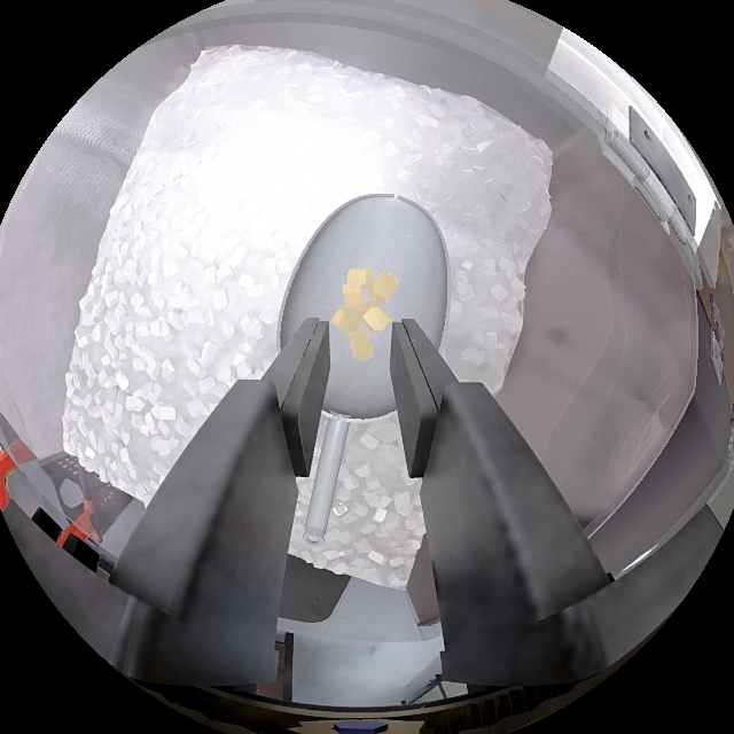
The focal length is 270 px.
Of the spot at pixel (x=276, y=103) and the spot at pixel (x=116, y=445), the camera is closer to the spot at pixel (x=276, y=103).
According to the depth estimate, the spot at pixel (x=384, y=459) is 17.5 centimeters from the camera.
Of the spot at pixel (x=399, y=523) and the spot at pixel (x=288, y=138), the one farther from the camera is the spot at pixel (x=399, y=523).
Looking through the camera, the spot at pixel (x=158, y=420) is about 15.0 centimeters away.
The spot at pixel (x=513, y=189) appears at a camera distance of 14.1 centimeters.
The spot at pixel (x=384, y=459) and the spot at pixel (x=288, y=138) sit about 23.0 centimeters from each other.
